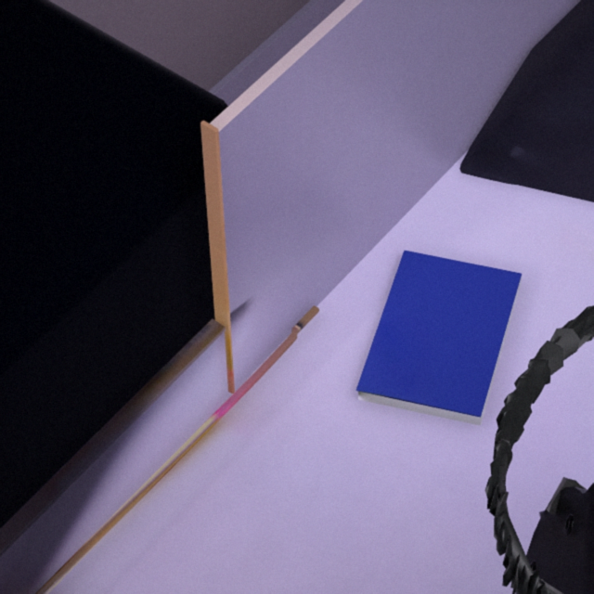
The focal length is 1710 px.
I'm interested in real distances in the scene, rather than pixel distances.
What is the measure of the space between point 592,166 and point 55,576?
1.217ft

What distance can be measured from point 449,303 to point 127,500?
193 millimetres

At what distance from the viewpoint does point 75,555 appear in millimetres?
787

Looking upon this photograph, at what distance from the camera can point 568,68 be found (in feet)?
3.223

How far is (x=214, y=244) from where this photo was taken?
0.754 meters

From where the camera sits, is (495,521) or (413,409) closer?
(495,521)

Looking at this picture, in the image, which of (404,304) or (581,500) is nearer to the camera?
(581,500)

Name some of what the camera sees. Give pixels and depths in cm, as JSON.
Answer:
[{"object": "blue box", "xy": [430, 295], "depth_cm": 87.3}, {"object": "thin brown strips", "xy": [200, 341], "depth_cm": 79.0}]

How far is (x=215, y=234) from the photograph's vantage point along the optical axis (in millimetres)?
747

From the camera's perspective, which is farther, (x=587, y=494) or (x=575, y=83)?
(x=575, y=83)

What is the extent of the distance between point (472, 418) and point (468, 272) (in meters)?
0.087

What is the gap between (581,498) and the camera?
0.432 m

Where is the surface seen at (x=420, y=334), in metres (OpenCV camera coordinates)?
(0.062, 0.019, 0.858)

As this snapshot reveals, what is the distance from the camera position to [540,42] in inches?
37.07

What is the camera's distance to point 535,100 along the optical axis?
0.967 meters

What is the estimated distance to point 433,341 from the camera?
2.806 feet

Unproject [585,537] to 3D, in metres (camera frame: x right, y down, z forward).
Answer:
(0.071, 0.059, 0.423)
